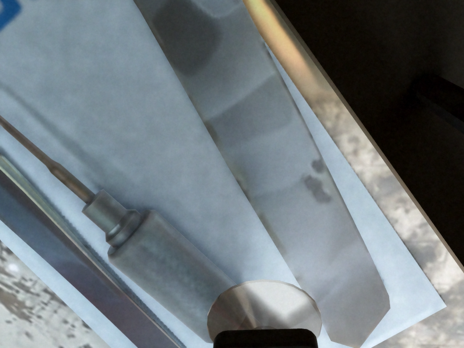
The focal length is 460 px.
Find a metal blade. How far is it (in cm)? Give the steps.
Location: (277, 158)
Opposite edges: (236, 179), (312, 136)
Size in the image = √((312 − 236)² + (179 − 136)²) = 87 px
Real size ≈ 2.2 cm
Distance = focal length × real size / size in the image = 460 × 2.2 / 87 = 11.6 cm
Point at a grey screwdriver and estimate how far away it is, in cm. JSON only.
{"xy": [161, 276], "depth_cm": 11.1}
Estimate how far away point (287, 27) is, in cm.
10.7
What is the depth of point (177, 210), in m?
0.122
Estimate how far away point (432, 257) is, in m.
0.130
